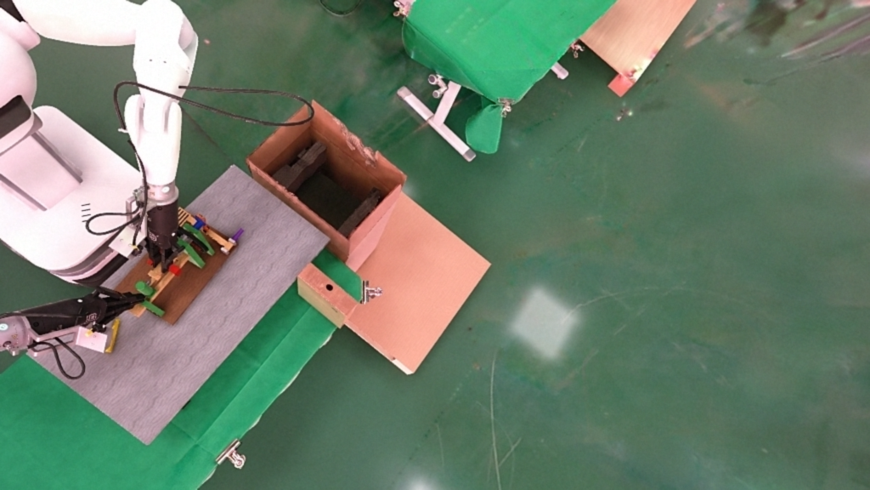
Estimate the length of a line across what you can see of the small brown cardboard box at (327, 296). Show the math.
Real span ≈ 19.5 cm
Opposite edges: (299, 273), (350, 316)
Apparent span = √((350 − 299)² + (316 − 273)²) = 67 px
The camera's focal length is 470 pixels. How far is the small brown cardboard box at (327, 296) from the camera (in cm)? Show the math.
Depth = focal length × real span ÷ apparent span = 470 × 19.5 ÷ 67 = 136.8 cm
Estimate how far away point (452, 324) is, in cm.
232.8
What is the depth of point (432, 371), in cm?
223.2
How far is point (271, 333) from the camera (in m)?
1.469
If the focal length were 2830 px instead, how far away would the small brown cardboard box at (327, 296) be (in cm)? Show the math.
Depth = focal length × real span ÷ apparent span = 2830 × 19.5 ÷ 67 = 823.7 cm
